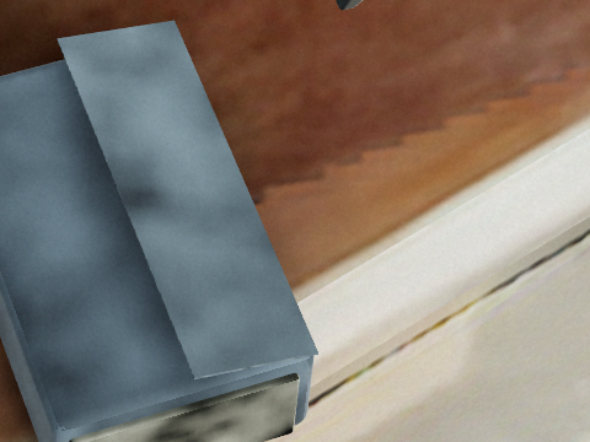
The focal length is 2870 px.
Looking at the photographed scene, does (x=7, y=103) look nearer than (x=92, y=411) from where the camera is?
No

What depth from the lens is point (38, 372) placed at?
1.743ft

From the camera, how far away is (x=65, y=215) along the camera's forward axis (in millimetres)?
549

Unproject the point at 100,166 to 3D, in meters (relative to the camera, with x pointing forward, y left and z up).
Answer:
(0.556, 0.038, 0.011)

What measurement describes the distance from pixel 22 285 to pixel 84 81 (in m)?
0.05

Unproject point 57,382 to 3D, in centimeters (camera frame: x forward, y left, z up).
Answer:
(52.9, 4.4, -3.0)

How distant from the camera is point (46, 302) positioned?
53.8 centimetres

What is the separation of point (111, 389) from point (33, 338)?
18 mm

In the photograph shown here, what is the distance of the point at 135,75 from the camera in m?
0.57

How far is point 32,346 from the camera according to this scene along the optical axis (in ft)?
1.75

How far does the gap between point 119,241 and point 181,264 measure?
14 mm

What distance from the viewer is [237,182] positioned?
555mm

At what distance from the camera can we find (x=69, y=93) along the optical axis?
1.854 feet

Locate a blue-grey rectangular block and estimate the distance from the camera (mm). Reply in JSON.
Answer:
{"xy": [171, 335], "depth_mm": 536}

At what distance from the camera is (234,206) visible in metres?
0.55
